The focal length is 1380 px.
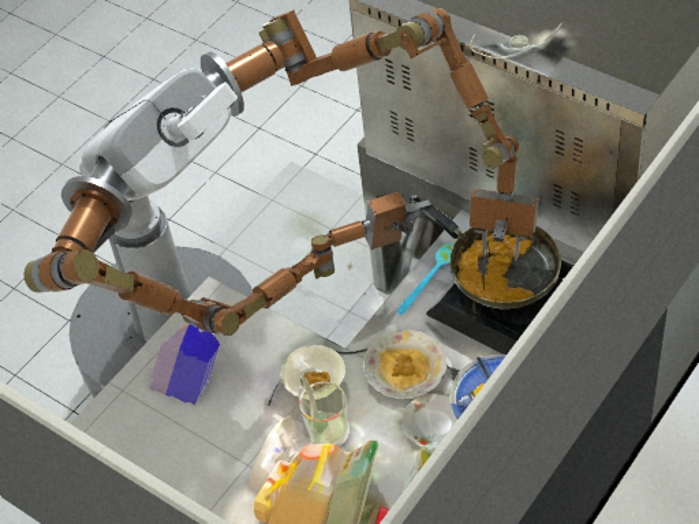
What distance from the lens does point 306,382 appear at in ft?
10.598

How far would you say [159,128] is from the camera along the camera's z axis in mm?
3126

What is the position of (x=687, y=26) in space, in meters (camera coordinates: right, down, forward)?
(0.784, -0.547, 3.212)

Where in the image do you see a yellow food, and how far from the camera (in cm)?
(389,359), 341.4 cm

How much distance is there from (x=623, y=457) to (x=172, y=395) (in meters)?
1.306

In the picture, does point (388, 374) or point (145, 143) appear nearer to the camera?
point (145, 143)

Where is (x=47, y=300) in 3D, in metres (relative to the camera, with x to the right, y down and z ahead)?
(-0.982, 0.126, 4.491)

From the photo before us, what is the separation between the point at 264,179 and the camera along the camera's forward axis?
4748 millimetres

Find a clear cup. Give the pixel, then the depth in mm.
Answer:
(329,396), 3292 mm

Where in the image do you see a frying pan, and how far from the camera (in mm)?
(545,254), 3414 mm

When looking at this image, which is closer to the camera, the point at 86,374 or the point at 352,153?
the point at 86,374

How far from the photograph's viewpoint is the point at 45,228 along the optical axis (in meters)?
4.694

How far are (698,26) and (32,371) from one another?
2291 millimetres

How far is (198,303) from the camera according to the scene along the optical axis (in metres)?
3.225

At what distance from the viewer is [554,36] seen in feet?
10.599

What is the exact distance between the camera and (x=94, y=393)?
3.934 m

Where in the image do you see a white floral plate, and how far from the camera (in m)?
(369, 367), 3.391 m

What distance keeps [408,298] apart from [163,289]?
715 millimetres

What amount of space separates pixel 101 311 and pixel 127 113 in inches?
37.55

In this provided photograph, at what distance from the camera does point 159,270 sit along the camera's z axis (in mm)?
3669

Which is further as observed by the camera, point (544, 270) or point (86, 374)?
point (86, 374)
